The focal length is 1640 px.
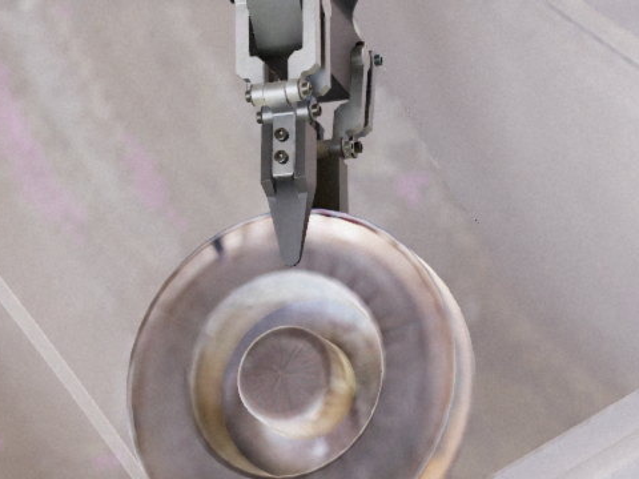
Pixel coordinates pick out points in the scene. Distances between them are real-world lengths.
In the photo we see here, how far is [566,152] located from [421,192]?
0.626 feet

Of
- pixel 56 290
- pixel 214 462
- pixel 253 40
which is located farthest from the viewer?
pixel 56 290

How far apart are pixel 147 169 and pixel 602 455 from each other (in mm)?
466

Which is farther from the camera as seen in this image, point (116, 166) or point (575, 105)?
point (116, 166)

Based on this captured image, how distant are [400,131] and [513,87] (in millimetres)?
176

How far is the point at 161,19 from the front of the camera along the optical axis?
95.9 centimetres

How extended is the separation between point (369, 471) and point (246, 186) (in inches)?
13.32

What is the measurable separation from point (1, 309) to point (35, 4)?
17.9 centimetres

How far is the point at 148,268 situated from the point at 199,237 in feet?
0.111

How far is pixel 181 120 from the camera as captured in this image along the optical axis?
951 millimetres

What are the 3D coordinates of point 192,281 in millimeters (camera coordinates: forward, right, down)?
(689, -54, 18)

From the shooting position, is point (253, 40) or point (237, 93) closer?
point (253, 40)

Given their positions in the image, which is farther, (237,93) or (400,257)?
(237,93)

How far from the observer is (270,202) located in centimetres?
68.0

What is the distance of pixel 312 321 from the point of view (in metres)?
0.693

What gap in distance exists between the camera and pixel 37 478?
0.884 metres

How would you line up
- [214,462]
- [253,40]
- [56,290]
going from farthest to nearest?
[56,290] > [253,40] > [214,462]

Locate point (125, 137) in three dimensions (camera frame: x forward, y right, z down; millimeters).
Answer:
(946, -112, -59)

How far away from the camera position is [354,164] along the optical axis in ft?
3.119

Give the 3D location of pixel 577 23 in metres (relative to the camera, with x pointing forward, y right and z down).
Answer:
(0.728, 0.114, -0.096)

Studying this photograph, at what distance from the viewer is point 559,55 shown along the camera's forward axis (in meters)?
0.724

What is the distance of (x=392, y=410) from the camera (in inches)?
25.16

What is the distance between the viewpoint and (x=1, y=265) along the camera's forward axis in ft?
3.036
